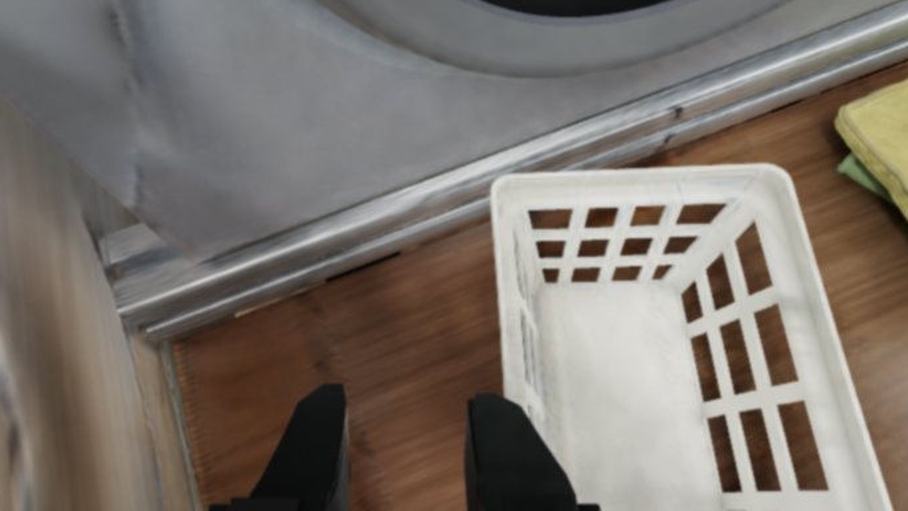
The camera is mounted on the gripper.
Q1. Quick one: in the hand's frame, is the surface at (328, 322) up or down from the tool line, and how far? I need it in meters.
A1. down 0.061 m

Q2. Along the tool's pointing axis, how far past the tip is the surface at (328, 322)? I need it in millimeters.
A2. 99 mm

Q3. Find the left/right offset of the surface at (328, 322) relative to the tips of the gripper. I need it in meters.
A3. left 0.033 m

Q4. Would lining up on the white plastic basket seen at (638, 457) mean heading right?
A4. yes

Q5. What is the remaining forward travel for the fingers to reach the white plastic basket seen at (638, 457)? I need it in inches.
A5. 1.8 in

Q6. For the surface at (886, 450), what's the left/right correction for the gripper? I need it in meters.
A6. right 0.178 m

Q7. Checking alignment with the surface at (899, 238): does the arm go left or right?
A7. right

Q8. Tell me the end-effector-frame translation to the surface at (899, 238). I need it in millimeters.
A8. right 212 mm, down 26 mm, forward 112 mm

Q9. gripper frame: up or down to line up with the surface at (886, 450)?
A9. down

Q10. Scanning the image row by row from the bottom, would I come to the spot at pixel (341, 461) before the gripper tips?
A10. yes

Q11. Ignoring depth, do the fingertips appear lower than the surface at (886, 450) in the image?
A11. no

